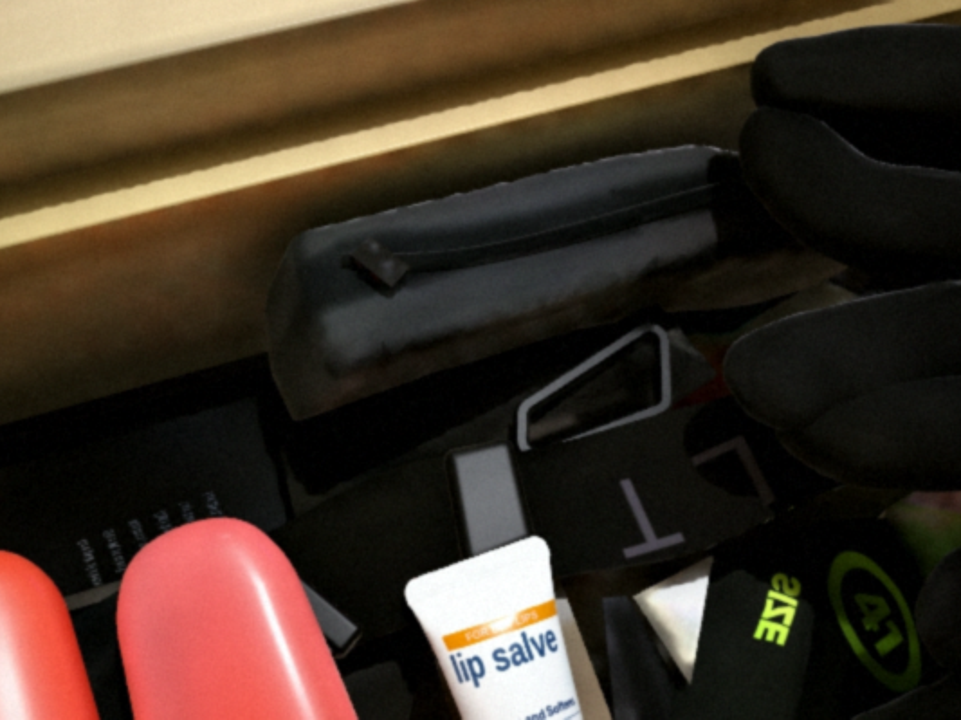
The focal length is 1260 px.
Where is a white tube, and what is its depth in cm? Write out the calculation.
Position in the image: (516, 621)
Opposite edges: (434, 652), (560, 627)
Apparent size = √((560 − 434)² + (652 − 627)²) = 128 px
True size ≈ 2.5 cm
Distance = focal length × true size / apparent size = 1260 × 2.5 / 128 = 24.6 cm
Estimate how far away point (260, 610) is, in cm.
22.4
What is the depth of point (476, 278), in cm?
24.2
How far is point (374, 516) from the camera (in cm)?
25.1
